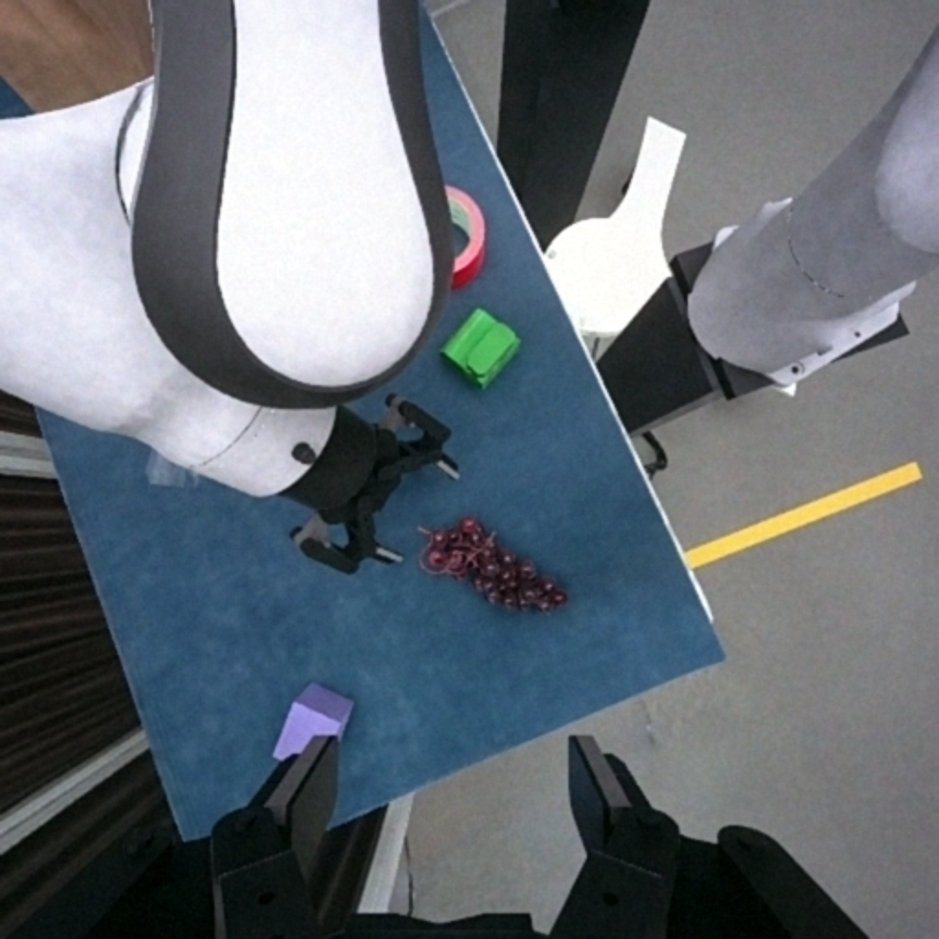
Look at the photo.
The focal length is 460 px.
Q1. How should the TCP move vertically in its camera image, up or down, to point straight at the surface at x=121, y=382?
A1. For the fingers to point right at the surface at x=121, y=382, the wrist-cam view says move up.

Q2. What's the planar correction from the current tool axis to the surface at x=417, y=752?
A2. To line the gripper up with the surface at x=417, y=752 in its own frame, it should move 0.049 m left and 0.175 m down.

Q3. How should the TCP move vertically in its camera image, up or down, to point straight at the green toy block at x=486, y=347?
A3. For the fingers to point right at the green toy block at x=486, y=347, the wrist-cam view says move up.

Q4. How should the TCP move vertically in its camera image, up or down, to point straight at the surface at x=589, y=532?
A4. For the fingers to point right at the surface at x=589, y=532, the wrist-cam view says move up.

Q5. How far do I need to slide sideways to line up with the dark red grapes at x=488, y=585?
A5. Laterally, the dark red grapes lie away from the gripper tips by 0.024 m right.

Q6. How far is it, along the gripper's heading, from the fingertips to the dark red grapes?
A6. In the pointing direction, the distance still to close between the jaws and the dark red grapes is 0.324 m.

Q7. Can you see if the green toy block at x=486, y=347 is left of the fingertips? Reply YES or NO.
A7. NO

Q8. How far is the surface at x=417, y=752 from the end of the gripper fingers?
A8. The gap from the gripper tips to the surface at x=417, y=752 is around 0.400 m.

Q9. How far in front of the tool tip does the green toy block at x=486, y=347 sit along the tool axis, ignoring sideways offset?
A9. The approach-axis offset between the TCP and the green toy block at x=486, y=347 is 0.316 m.

